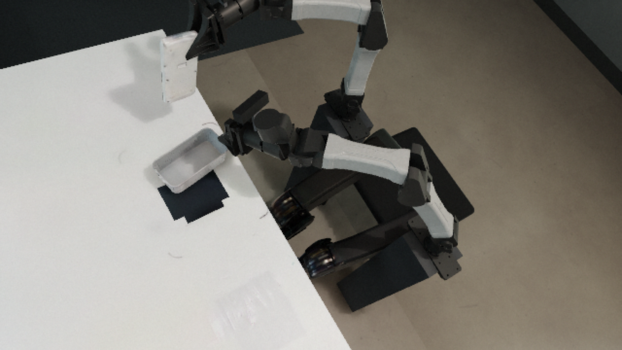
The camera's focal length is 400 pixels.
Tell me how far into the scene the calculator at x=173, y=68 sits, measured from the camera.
0.910 metres.
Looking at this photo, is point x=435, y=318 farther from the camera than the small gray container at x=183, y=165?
Yes.
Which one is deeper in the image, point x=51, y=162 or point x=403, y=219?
Point x=403, y=219, it's more distant.
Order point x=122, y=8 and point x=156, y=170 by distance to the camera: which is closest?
Going with point x=156, y=170.
